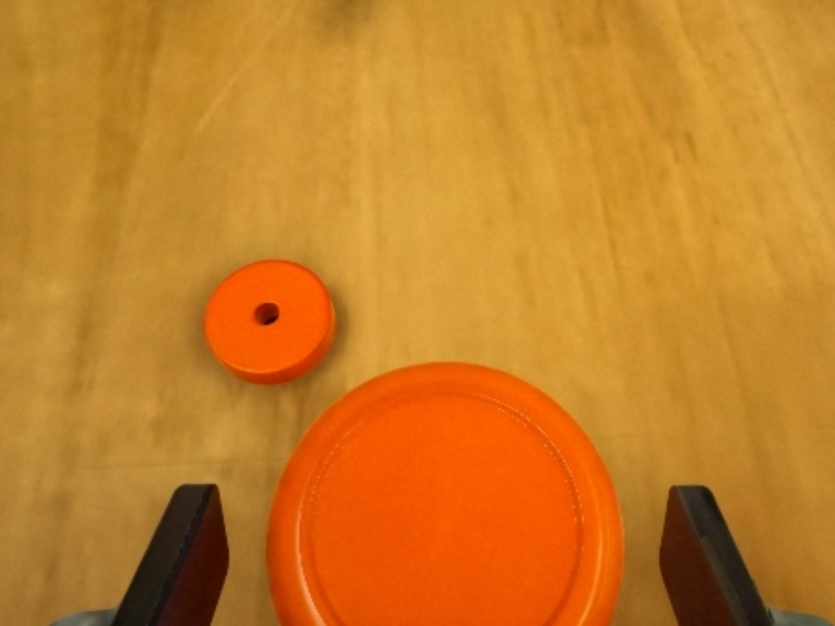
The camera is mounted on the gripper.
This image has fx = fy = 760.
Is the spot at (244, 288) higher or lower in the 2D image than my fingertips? higher
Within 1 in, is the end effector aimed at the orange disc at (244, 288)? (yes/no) no
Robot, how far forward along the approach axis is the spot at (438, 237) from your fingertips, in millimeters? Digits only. 100
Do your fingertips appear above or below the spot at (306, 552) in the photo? above
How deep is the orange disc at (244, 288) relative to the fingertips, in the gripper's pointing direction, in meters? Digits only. 0.074
